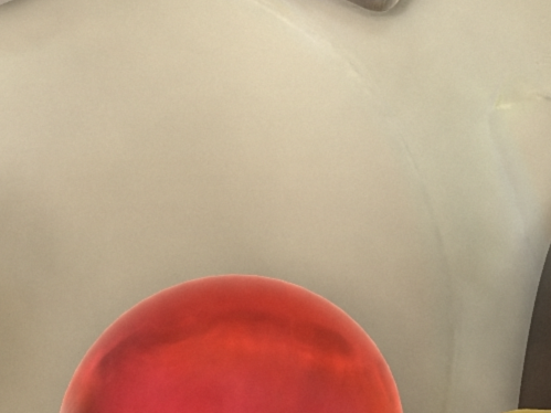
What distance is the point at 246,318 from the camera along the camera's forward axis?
0.284 ft

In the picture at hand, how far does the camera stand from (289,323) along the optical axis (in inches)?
3.46

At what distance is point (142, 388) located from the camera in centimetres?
7.8

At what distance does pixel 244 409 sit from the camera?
0.076 meters

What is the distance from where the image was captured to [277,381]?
7.9 cm

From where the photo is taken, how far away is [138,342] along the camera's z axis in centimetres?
8.5
